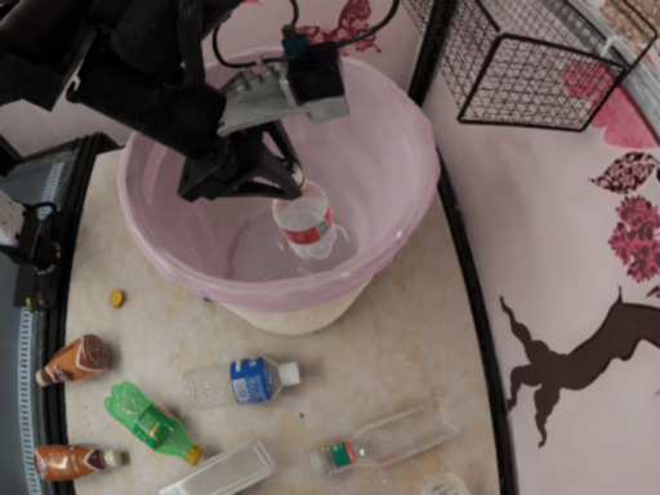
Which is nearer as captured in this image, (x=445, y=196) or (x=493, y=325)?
(x=493, y=325)

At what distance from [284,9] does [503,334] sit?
65.9cm

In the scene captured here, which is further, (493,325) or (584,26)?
(493,325)

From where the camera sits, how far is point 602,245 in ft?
0.943

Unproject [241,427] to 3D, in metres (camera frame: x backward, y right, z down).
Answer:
(-0.422, -0.127, 0.258)

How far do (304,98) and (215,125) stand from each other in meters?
0.067

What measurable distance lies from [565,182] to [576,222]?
5.1cm

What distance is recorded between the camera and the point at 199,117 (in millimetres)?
205

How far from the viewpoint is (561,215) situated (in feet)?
1.156

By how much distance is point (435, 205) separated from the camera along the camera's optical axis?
583 millimetres

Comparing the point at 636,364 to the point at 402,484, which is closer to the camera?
the point at 636,364

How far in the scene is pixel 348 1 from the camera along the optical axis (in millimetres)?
467

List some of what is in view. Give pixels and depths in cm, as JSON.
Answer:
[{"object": "green plastic bottle", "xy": [145, 423], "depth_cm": 35.9}, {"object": "clear plastic bottle", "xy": [290, 217], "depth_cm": 33.0}, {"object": "brown plastic bottle", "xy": [58, 460], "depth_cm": 31.5}]

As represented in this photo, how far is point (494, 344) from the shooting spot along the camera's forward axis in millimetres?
517

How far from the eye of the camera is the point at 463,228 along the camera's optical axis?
582mm

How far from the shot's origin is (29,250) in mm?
381

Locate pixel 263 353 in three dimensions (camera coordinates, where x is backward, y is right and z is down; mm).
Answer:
(-468, -97, 156)

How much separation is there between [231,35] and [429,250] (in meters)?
0.519
